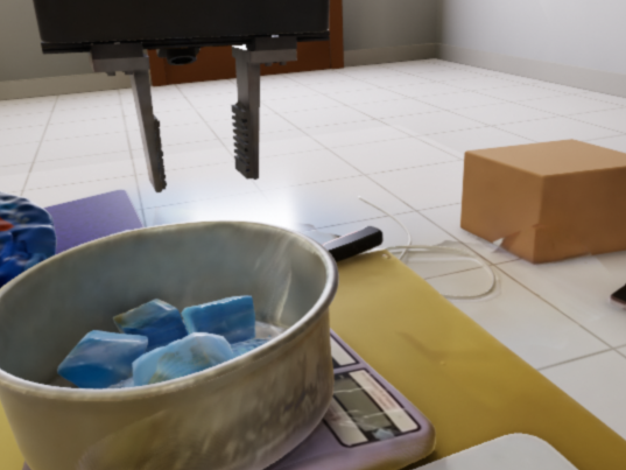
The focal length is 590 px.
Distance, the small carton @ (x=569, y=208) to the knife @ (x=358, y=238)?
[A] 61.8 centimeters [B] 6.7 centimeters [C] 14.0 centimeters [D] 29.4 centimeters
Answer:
[A]
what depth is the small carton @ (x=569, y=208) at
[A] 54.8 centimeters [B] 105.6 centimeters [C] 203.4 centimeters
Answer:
[B]
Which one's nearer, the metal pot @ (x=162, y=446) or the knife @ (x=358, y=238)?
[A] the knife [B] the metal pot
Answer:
[B]
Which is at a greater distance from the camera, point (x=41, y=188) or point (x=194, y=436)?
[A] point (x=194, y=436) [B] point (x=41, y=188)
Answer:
[B]
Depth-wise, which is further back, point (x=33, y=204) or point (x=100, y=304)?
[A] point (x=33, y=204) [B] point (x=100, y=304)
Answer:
[A]
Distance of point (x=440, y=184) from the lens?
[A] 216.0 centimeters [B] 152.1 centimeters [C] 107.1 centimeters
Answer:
[B]
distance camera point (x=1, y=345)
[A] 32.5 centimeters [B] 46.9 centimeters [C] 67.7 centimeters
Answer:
[A]
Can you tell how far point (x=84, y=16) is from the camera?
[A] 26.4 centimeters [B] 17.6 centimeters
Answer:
[A]
